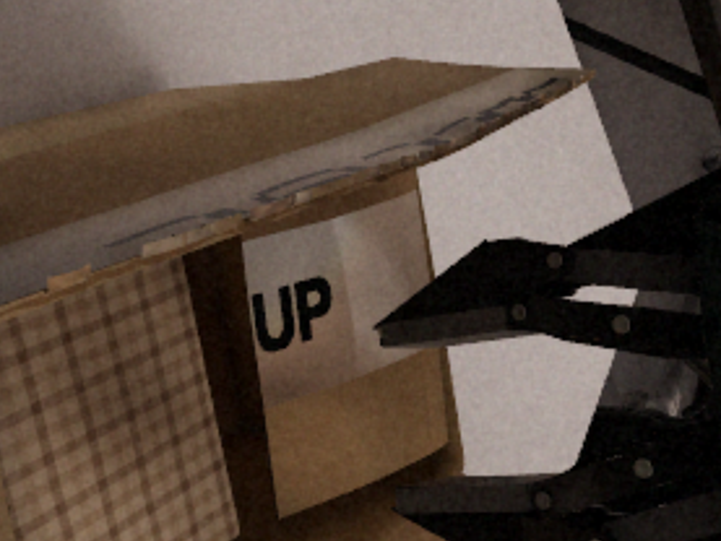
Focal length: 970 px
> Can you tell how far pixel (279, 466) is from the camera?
Around 0.306m.
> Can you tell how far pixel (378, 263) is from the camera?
Around 0.308m.
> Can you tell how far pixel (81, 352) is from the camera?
Around 0.258m.
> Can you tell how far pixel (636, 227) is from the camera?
Around 0.222m.
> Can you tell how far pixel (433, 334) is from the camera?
Around 0.246m.
